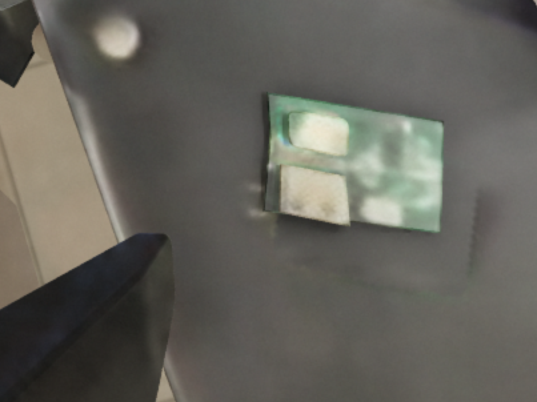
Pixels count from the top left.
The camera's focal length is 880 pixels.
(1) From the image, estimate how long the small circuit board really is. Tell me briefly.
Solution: I'd say 0.037 meters.
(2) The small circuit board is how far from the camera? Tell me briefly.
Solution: That's 0.185 meters.
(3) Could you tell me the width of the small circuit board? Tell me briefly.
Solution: Approximately 0.025 meters.
